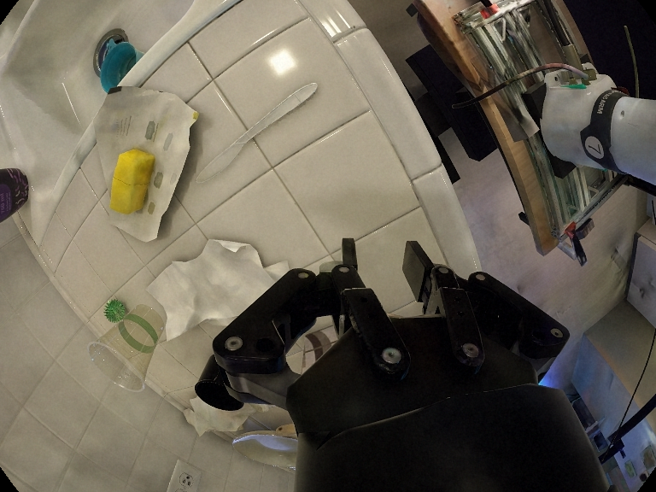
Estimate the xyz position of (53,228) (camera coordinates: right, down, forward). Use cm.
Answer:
(-45.0, -2.9, 28.3)

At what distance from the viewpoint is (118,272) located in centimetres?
31.4

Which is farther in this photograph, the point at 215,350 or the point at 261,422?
the point at 261,422

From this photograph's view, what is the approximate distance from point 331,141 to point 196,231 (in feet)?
0.591

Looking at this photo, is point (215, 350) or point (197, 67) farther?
point (197, 67)

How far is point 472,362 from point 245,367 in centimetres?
6.8

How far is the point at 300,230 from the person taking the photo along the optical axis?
0.285 m

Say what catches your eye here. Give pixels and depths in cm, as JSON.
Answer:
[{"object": "clear cup", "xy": [132, 353], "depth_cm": 25.9}, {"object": "plastic knife", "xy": [302, 96], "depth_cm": 22.3}, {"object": "wax paper", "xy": [161, 131], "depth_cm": 23.4}, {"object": "yellow butter", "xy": [134, 167], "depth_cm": 22.2}]

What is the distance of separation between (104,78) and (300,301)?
21.63 inches

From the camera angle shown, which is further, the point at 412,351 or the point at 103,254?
the point at 103,254

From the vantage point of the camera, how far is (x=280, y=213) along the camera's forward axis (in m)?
0.277

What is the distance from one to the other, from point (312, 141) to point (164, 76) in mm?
177

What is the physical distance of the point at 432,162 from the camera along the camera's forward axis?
24.8 cm

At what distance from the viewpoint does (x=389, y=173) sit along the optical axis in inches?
10.14

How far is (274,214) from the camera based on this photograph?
27.8 centimetres

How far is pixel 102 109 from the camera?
198 millimetres

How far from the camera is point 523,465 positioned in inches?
0.91

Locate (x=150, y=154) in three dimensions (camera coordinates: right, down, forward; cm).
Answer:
(-19.5, -10.1, 24.4)
